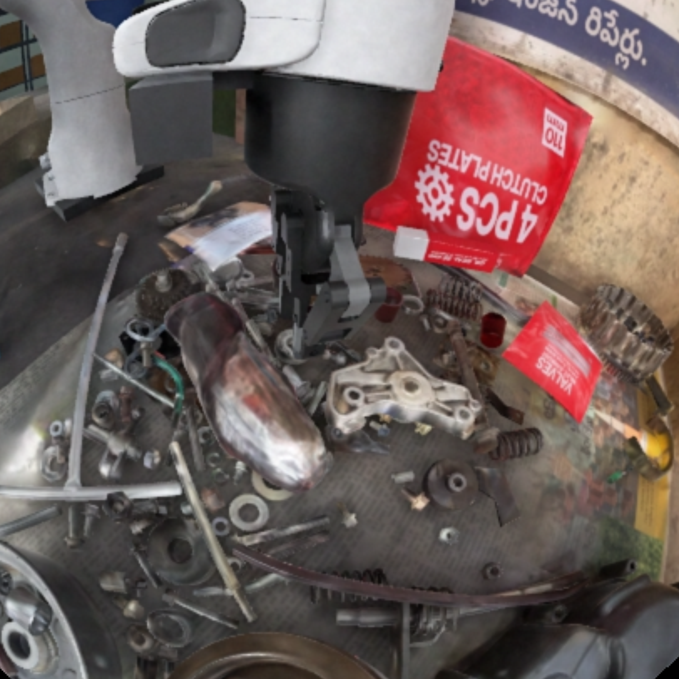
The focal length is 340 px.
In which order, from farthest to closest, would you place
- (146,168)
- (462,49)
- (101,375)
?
1. (146,168)
2. (462,49)
3. (101,375)

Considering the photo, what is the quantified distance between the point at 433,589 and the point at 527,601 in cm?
5.8

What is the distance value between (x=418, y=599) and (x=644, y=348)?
0.316 meters

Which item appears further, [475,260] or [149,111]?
[475,260]

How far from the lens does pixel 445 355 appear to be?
25.8 cm

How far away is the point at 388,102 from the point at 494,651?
0.896ft

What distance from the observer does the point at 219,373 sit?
18.4cm

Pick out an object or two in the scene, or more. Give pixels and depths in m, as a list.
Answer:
- clutch basket (641,360): 0.251 m
- silver metal casting (428,395): 0.203 m

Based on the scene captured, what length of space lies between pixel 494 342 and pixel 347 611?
0.238 metres

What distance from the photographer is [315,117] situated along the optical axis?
0.326 ft

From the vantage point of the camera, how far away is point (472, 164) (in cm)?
28.8

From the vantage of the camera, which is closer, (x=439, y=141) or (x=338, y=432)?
(x=338, y=432)

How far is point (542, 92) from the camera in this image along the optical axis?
9.30 inches

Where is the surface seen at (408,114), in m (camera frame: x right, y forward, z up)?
(0.029, 0.113, 0.090)

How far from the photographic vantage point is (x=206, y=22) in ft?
0.204

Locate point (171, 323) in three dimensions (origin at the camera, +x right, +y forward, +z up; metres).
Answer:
(-0.112, 0.205, 0.009)

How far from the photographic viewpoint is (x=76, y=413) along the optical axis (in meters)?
0.175

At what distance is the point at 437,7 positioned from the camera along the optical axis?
69mm
